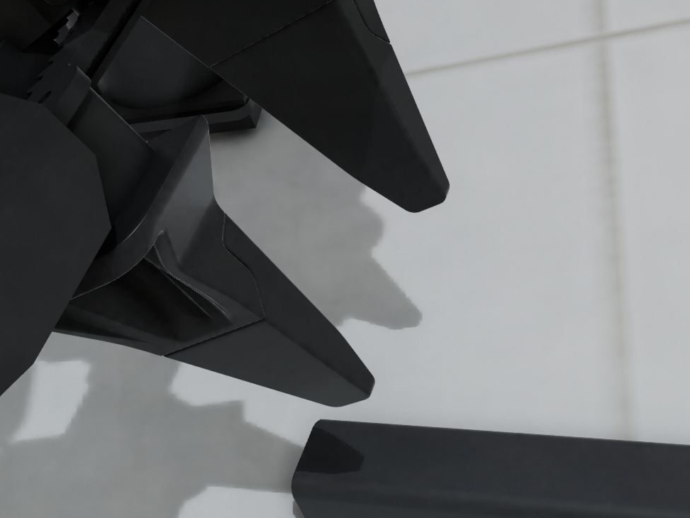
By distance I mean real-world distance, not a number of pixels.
est. distance the point at (x=160, y=316) to the point at (x=361, y=257): 17 centimeters
3D dist the point at (x=580, y=234) to the point at (x=284, y=401): 9 centimeters
the point at (x=349, y=197) distance from the point at (x=338, y=347): 18 centimeters
farther from lens, the point at (x=475, y=358) or the point at (x=338, y=347): the point at (x=475, y=358)
closer to viewer the point at (x=580, y=234) vs the point at (x=160, y=316): the point at (x=160, y=316)
the point at (x=361, y=257) depth value: 43 centimeters
estimated depth of the point at (x=349, y=197): 45 centimeters
